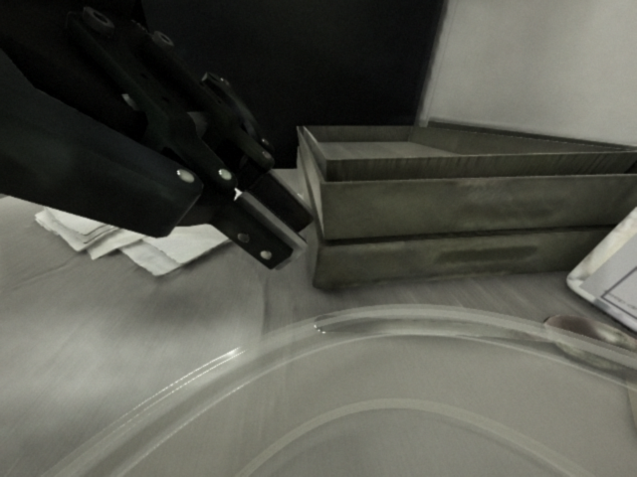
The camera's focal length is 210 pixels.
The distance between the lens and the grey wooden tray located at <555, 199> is 6.2 inches.
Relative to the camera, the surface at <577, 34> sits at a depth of 9.4 inches.
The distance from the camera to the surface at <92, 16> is 2.4 inches.
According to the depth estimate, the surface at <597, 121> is 8.9 inches from the camera.
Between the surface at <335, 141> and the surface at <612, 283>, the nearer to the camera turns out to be the surface at <612, 283>.
